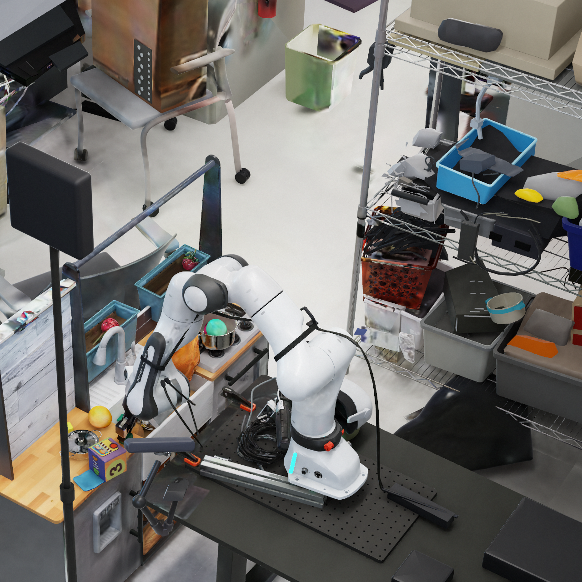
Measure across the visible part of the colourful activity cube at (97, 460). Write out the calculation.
Real span ≈ 10.5 cm
Edges: (89, 446), (108, 480)
Span in the image = √((108 − 89)² + (480 − 446)²) = 39 px
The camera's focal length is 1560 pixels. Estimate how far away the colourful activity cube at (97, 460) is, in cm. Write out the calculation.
Depth = focal length × real span / span in the image = 1560 × 10.5 / 39 = 420.0 cm
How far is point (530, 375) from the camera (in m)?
5.21
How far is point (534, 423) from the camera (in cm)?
522.9
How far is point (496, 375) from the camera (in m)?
5.28
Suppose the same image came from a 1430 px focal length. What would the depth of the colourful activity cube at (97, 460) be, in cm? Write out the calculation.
Depth = focal length × real span / span in the image = 1430 × 10.5 / 39 = 385.0 cm
